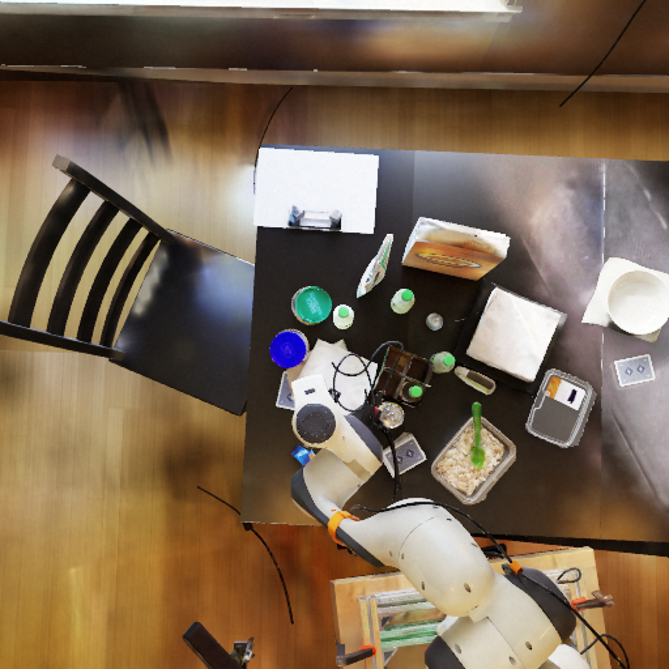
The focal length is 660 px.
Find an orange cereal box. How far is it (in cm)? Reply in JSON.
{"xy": [425, 246], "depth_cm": 139.0}
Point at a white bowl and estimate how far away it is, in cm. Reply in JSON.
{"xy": [629, 297], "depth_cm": 161.5}
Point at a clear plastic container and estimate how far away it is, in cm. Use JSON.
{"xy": [557, 396], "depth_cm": 160.0}
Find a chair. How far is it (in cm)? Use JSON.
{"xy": [188, 339], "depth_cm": 189.7}
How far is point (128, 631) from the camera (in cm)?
228.2
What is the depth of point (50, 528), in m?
2.313
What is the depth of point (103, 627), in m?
2.284
